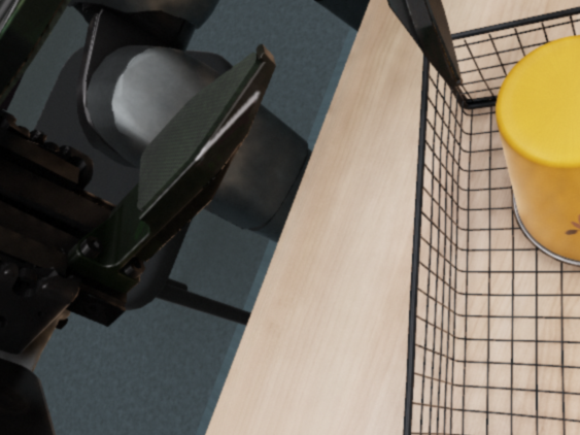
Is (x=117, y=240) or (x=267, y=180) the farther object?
(x=267, y=180)

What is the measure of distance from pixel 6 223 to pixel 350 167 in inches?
11.49

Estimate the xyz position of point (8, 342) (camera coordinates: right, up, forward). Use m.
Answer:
(-0.075, -0.033, 0.162)

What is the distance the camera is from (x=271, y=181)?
1.562 feet

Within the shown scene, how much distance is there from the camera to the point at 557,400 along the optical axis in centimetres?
31.9

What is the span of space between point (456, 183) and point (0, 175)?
10.58 inches

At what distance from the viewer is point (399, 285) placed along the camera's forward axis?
0.381m

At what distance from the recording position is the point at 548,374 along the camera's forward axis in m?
0.325

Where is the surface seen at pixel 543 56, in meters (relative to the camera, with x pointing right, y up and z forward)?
(0.106, 0.067, 0.255)

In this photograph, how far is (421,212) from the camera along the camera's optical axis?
303 millimetres

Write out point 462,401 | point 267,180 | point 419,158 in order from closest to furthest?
point 419,158 → point 462,401 → point 267,180

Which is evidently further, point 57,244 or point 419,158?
point 419,158

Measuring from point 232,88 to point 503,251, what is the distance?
253 millimetres

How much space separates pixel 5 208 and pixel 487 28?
25.5 cm

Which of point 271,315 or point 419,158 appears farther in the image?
point 271,315

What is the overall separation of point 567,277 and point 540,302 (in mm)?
20

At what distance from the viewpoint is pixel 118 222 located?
0.597ft

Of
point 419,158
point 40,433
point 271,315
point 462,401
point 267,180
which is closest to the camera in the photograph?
point 40,433

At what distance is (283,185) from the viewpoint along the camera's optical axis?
48.2 cm

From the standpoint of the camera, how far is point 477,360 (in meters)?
0.344

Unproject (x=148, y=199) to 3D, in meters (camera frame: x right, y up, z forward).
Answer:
(-0.037, 0.005, 0.157)

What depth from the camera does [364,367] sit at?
0.375 meters
